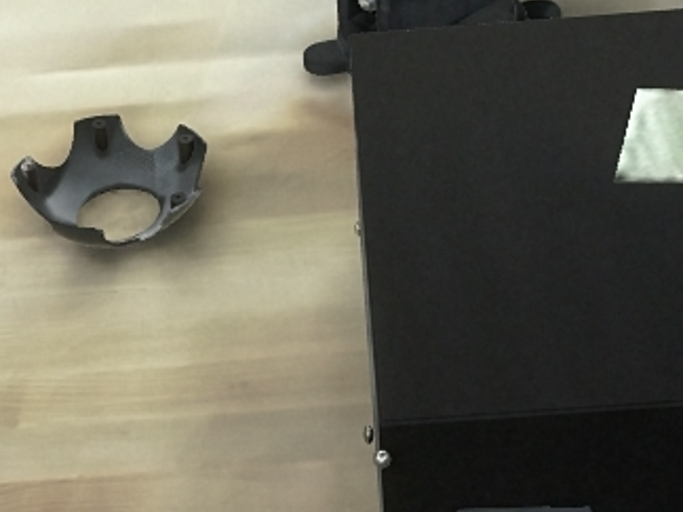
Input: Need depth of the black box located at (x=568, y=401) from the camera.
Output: 1.19 m
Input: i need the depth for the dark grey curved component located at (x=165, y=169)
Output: 1.58 m
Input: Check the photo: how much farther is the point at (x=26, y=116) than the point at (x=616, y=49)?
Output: 0.25 m
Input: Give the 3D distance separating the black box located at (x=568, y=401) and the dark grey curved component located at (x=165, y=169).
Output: 0.46 m
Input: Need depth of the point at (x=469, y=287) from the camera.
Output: 1.26 m
